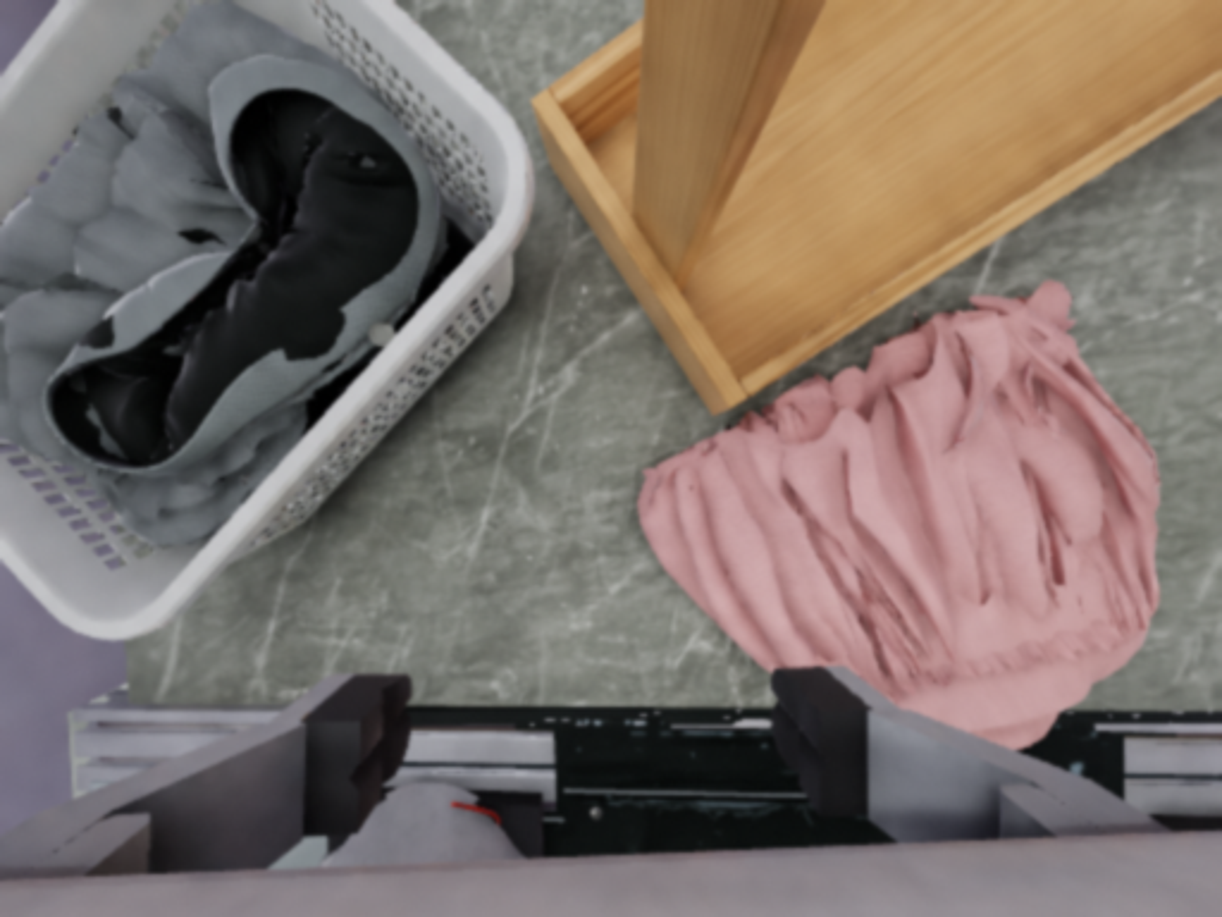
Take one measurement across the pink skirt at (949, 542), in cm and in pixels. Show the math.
Real size ≈ 28.2 cm
Endpoints: (752, 657), (1140, 432)
Apparent size = √((1140 − 752)² + (657 − 432)²) = 449 px
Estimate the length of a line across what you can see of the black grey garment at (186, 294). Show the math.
Real size ≈ 26.6 cm
Endpoints: (62, 462), (353, 71)
Apparent size = √((353 − 62)² + (462 − 71)²) = 487 px
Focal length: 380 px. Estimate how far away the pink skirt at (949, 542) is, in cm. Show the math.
Depth = focal length × real size ÷ apparent size = 380 × 28.2 ÷ 449 = 23.9 cm
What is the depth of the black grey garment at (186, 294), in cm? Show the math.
Depth = focal length × real size ÷ apparent size = 380 × 26.6 ÷ 487 = 20.8 cm
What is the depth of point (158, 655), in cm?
32.0
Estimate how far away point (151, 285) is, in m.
0.20
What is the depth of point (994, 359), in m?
0.24
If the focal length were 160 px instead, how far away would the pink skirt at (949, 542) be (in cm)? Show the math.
Depth = focal length × real size ÷ apparent size = 160 × 28.2 ÷ 449 = 10.0 cm
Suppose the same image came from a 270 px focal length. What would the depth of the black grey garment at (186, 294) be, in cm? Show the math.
Depth = focal length × real size ÷ apparent size = 270 × 26.6 ÷ 487 = 14.7 cm
